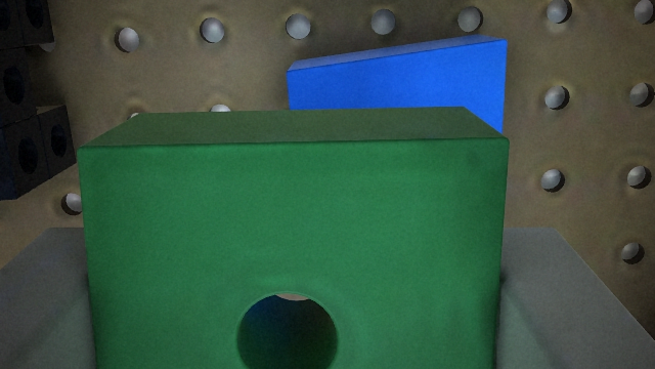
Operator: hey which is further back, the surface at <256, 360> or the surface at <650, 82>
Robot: surface at <650, 82>
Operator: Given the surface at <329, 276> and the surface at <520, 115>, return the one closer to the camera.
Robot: surface at <329, 276>
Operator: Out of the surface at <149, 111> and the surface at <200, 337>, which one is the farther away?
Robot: surface at <149, 111>
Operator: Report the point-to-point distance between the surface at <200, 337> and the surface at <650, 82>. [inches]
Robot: 6.3
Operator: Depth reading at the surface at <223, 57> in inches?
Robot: 7.8
